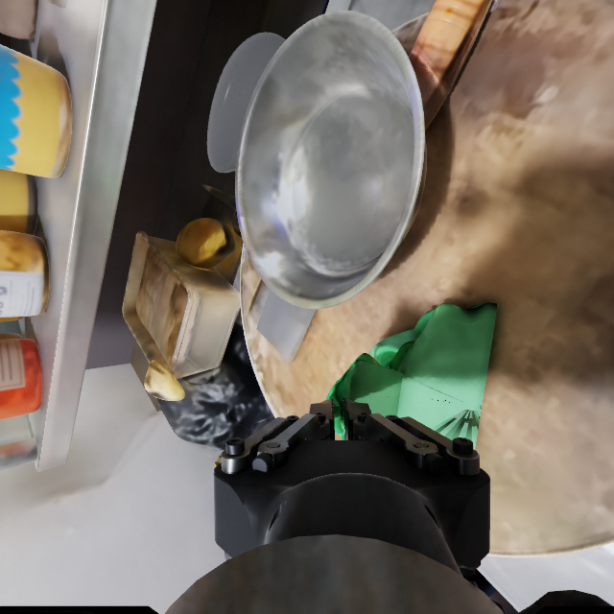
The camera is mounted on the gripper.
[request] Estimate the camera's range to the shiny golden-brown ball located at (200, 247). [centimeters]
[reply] Approximately 50.2 cm.
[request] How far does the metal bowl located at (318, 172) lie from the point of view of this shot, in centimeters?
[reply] 30.8 cm from the camera.
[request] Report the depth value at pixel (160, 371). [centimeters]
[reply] Roughly 46.2 cm.
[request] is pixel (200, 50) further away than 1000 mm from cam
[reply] No.
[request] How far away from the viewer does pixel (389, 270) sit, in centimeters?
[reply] 29.6 cm, roughly.
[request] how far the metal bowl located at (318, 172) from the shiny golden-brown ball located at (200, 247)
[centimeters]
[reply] 25.9 cm
